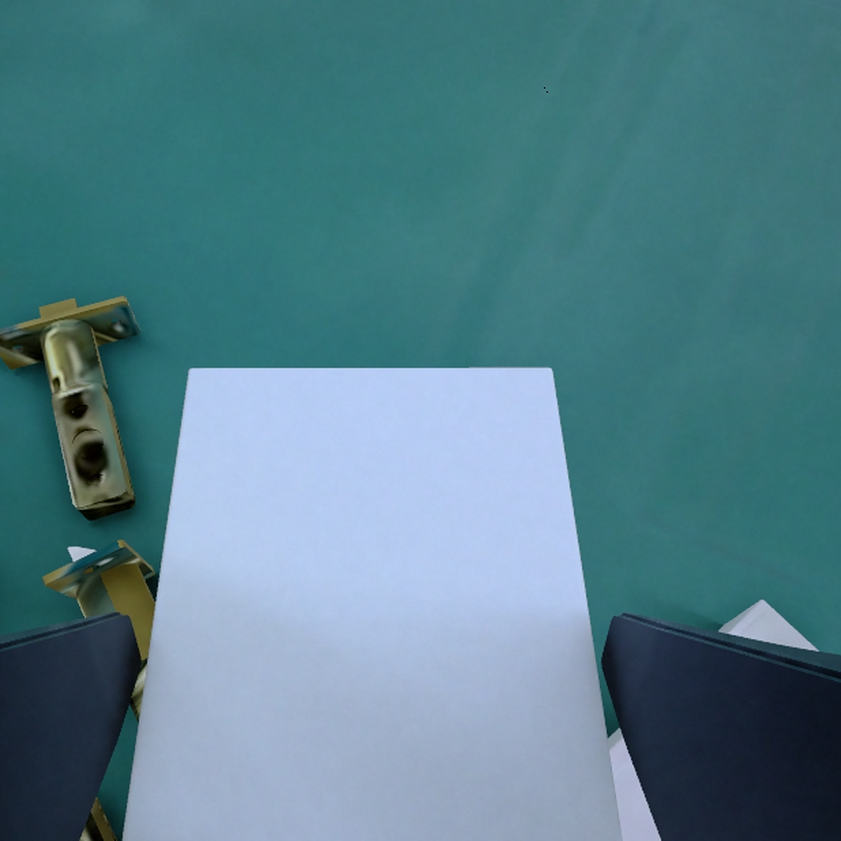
Input: How far forward along the tool axis does the spot at (96, 461) sit relative to the gripper's fingertips (millimeters)?
Output: 151
Input: What is the separation between the fingertips and the brass latch at (81, 395) (millimeters)?
Output: 219
Input: How far to the left or right of where the gripper is pointing is the spot at (96, 461) (millimeters)? Positive means right.
Output: -106
Input: How far is the fingertip position from the spot at (425, 394) (millimeters)?
Output: 47
